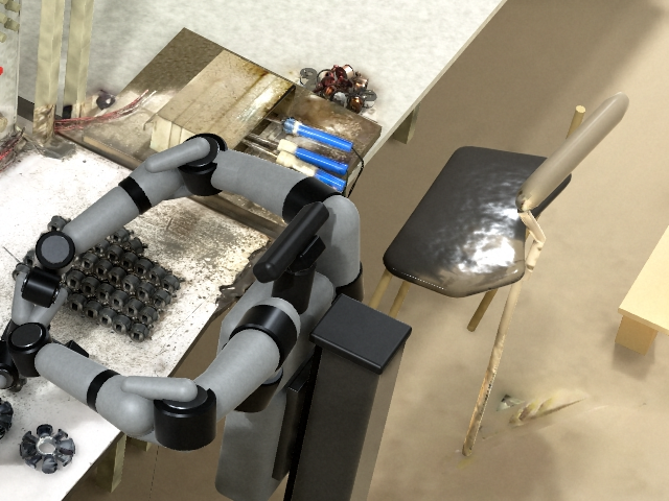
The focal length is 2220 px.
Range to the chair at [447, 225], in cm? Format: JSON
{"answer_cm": 453}

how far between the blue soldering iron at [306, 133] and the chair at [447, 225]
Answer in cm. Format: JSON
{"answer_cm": 45}

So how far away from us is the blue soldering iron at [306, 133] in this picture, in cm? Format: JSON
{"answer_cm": 422}

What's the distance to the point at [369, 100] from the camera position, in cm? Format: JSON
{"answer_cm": 436}

